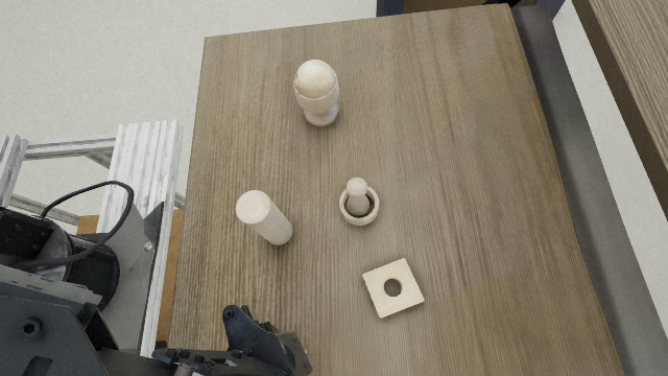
The z-distance from the camera to the surface at (570, 288) is 313 millimetres.
Looking through the camera, the wooden ring at (343, 194) is about 349 millimetres away.
From the viewpoint of this photo, the wooden egg cup at (324, 107) is 358 millimetres away.
